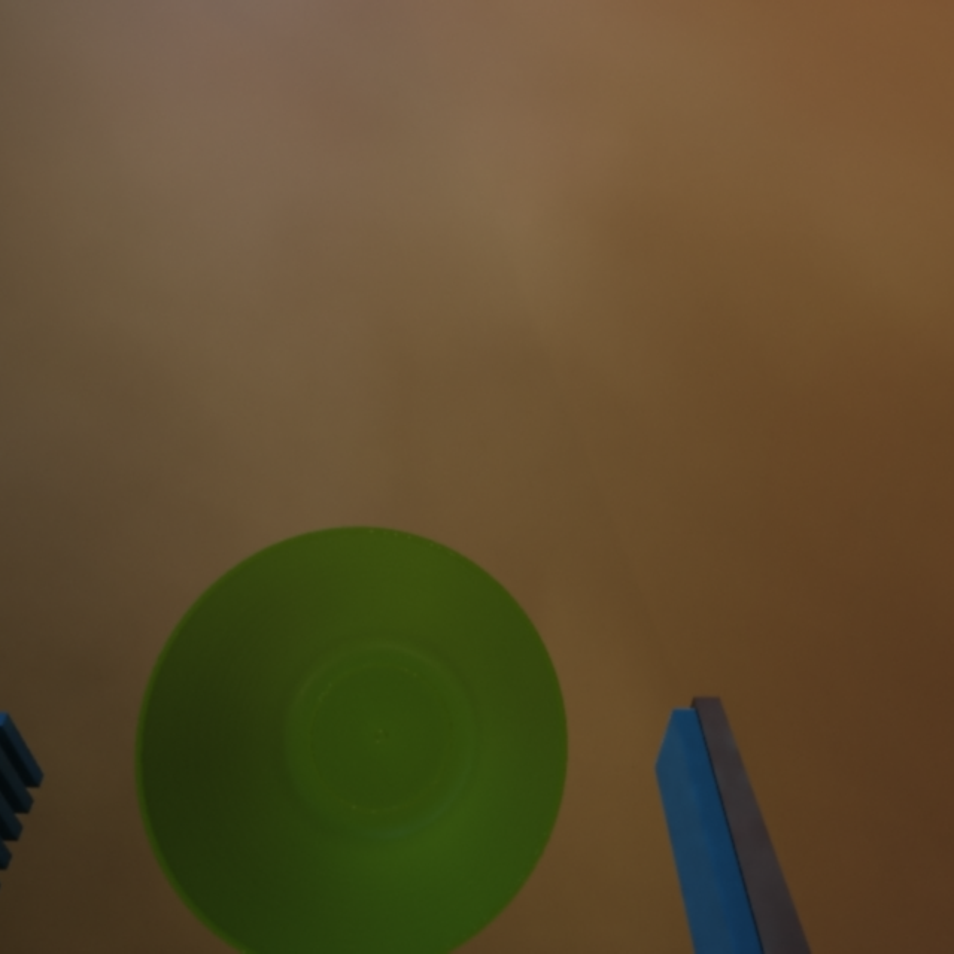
The gripper must shift which way to line up with the green plastic cup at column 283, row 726, left or right?
left
The gripper must shift which way to line up with the point at column 677, row 693, left or right?
right
The gripper must shift which way to line up with the point at column 757, row 17, left or right?
right
Compute the distance along the gripper's forward axis from the finger tips to the green plastic cup.
58 mm
How far ahead of your fingertips is the point at column 757, row 17, counting only the way the gripper faces?
267 mm
How far must I push the gripper forward so the fingertips line up with the point at column 677, row 693?
68 mm
